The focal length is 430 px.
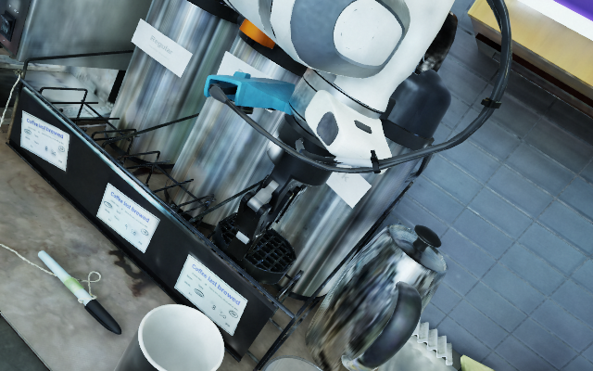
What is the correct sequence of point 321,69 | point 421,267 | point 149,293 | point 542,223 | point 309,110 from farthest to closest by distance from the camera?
point 542,223 > point 149,293 > point 421,267 > point 309,110 > point 321,69

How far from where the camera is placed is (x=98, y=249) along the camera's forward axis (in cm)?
56.8

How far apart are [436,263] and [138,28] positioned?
559 mm

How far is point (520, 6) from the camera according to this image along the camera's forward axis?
0.422 metres

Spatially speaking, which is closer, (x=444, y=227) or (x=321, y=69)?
(x=321, y=69)

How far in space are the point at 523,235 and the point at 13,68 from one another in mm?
970

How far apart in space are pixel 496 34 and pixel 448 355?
1.845ft

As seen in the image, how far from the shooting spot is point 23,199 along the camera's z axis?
572mm

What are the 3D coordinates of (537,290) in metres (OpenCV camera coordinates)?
(0.417, 0.182, 0.750)

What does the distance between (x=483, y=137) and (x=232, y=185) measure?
1.413 ft

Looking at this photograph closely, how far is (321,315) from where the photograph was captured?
1.958ft

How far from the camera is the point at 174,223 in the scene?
1.750ft

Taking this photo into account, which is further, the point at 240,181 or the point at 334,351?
the point at 240,181

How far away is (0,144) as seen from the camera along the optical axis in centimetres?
63.9

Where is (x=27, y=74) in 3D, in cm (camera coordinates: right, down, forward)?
(-51.0, -21.0, 82.4)

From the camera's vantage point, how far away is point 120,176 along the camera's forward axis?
55.7 cm

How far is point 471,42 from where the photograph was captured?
72.1cm
